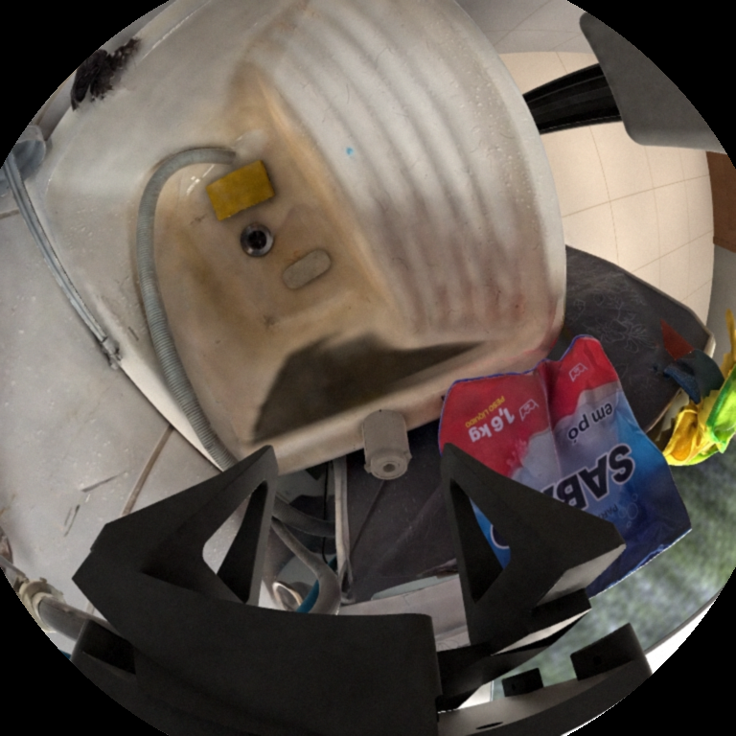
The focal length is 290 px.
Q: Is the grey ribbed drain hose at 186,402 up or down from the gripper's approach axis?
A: Shift down.
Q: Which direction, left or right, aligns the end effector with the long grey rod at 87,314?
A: The long grey rod at 87,314? left.
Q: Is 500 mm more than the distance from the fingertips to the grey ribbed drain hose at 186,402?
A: Yes
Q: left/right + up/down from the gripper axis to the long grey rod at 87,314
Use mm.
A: Go 286 mm left and 50 mm up.
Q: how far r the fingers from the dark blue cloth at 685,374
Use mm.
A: I'd put it at 366 mm.
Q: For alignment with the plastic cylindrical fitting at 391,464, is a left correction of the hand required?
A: No
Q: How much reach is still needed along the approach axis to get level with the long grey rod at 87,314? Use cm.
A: Around 11.7 cm forward.
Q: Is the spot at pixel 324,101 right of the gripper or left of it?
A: Left, I think.
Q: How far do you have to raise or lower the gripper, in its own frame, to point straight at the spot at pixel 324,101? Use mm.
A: You'd move 241 mm up.
